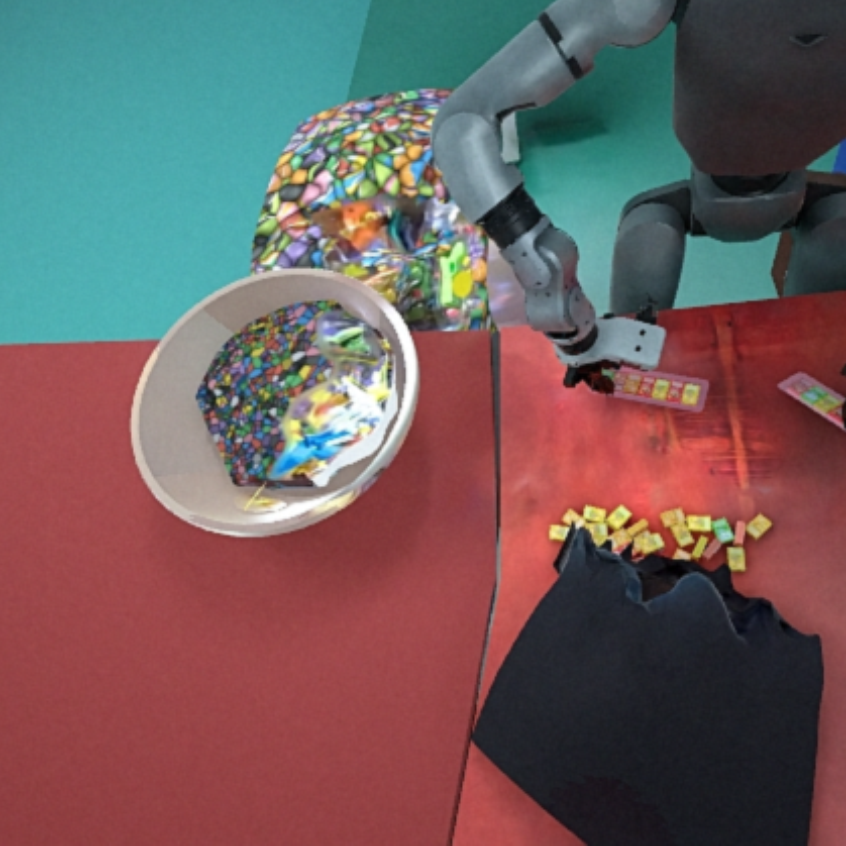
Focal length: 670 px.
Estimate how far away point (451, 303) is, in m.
1.22
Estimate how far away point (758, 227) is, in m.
0.87
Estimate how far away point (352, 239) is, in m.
1.29
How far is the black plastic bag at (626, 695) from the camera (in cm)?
61.5
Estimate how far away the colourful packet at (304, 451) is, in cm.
91.2
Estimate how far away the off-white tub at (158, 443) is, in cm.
88.7
